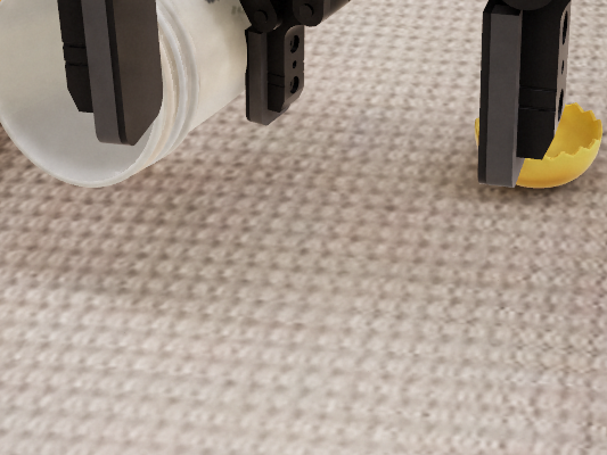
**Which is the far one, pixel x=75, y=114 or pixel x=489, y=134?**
Pixel x=75, y=114.

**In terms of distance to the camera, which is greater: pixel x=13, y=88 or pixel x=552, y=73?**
Pixel x=13, y=88.

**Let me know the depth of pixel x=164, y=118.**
Approximately 56.1 centimeters.

